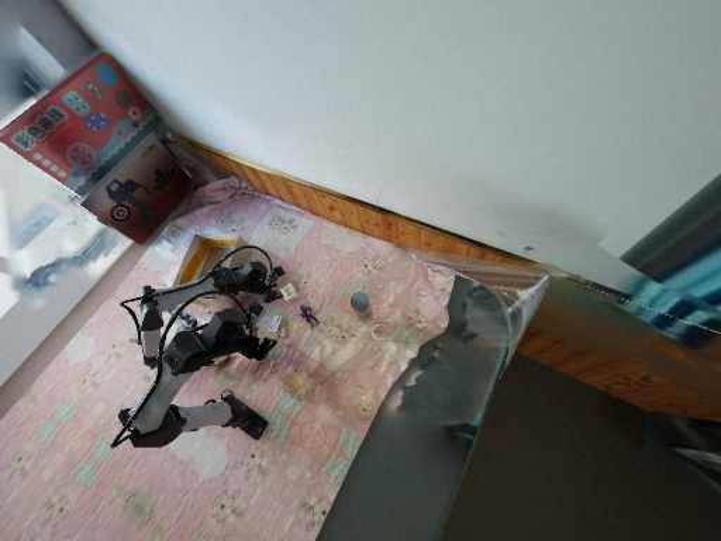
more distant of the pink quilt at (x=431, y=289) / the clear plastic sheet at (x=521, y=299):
the pink quilt
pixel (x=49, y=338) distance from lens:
4.7 feet
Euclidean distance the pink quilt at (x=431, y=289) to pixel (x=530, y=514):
3.7 feet
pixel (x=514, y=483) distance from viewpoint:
4.7 feet
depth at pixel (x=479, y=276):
3.9 feet
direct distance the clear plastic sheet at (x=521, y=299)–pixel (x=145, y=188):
5.7 feet
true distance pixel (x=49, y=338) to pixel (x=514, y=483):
7.4 feet
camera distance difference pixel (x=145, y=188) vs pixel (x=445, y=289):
1.0 feet
